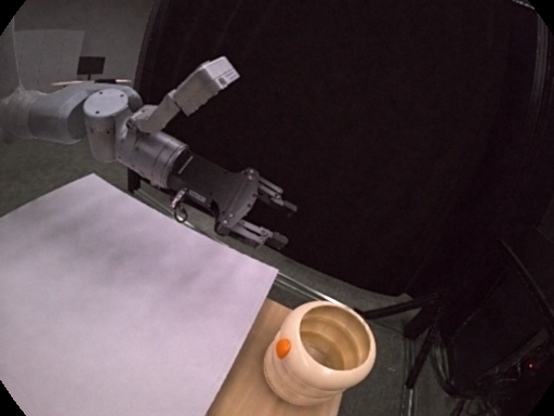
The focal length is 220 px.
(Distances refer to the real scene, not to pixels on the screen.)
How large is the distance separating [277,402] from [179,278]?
0.205 meters

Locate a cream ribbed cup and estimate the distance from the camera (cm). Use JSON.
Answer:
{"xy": [326, 336], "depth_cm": 24.9}

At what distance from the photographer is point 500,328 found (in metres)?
0.541

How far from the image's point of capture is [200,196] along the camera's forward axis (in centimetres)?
23.5

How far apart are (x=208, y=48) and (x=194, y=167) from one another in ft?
3.812

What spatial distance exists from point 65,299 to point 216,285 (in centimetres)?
21.6

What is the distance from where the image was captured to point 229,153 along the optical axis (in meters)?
1.121

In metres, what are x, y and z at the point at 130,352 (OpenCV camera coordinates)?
(-0.155, 0.153, 0.167)

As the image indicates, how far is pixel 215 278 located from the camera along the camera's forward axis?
303 millimetres

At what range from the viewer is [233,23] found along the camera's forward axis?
34.30 inches

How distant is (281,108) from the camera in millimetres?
987

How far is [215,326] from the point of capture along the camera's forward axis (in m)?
0.237

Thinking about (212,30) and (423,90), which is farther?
(212,30)

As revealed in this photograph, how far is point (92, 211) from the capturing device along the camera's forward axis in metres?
0.320

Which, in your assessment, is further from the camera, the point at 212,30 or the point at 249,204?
the point at 212,30

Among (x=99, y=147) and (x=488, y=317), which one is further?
(x=488, y=317)

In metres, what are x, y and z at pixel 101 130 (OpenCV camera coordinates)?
(-0.202, -0.089, 0.191)

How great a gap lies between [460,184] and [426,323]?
2.362 feet
